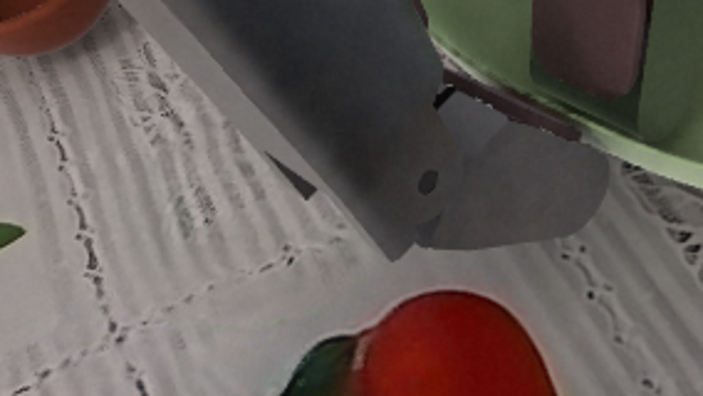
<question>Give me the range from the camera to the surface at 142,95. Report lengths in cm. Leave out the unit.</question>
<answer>33.7</answer>
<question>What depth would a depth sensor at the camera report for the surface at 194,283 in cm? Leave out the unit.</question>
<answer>29.7</answer>
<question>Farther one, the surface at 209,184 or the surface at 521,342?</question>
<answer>surface at 209,184</answer>
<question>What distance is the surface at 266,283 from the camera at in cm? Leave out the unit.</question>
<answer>29.1</answer>
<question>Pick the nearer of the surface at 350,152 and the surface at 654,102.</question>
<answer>surface at 350,152</answer>
